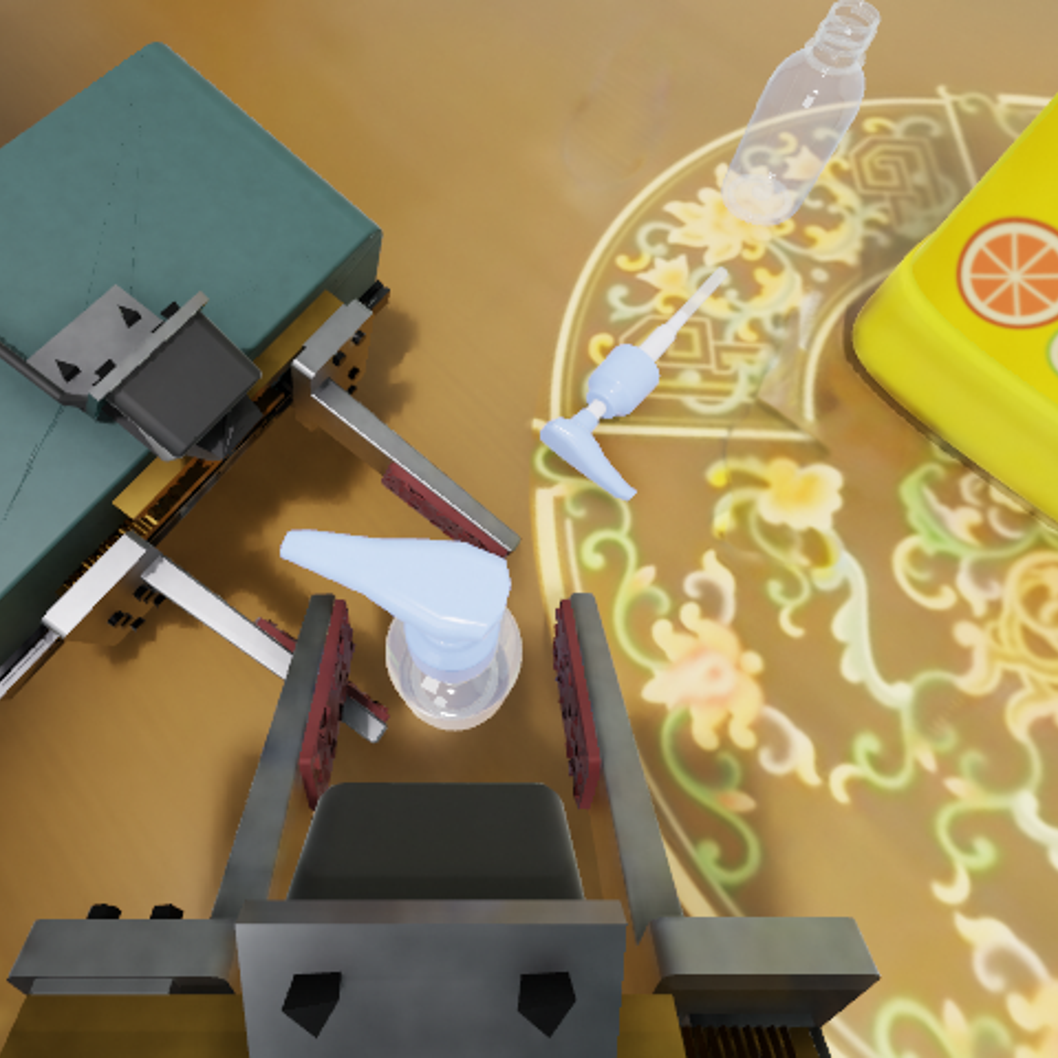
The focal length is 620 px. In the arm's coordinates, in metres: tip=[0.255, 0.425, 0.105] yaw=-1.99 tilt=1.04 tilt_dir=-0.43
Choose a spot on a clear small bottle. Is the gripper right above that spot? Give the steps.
Clear small bottle: pixel (787, 120)
Spot straight below the gripper: (453, 643)
Gap right in the image: about 0.123 m
Gap up in the image: about 0.193 m
Image right, in the arm's axes = (cos(yaw), sin(yaw)) = (cos(-1.99), sin(-1.99)) = (-0.407, -0.913)
Image up, in the arm's axes = (-sin(yaw), cos(yaw)) = (0.913, -0.407)
Move = gap right * image right + gap up * image up = 0.123 * (-0.407, -0.913) + 0.193 * (0.913, -0.407) = (0.126, -0.191) m
New position = tip + move = (0.255, 0.425) + (0.126, -0.191) = (0.381, 0.234) m
Length of the move = sqrt(0.126^2 + (-0.191)^2) = 0.229 m
Lined up (within 0.02 m)? 0.229 >= 0.02, so no
